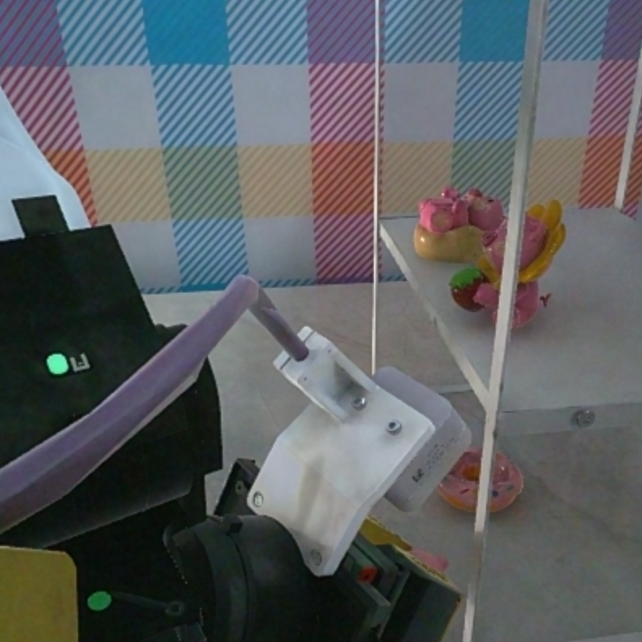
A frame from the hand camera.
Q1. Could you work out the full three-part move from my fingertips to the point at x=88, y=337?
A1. 6 cm left, 3 cm up, 7 cm forward

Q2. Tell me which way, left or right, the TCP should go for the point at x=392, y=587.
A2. right

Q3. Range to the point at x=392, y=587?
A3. 26 cm

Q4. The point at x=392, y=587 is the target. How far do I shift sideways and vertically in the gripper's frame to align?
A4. 1 cm right, 6 cm down

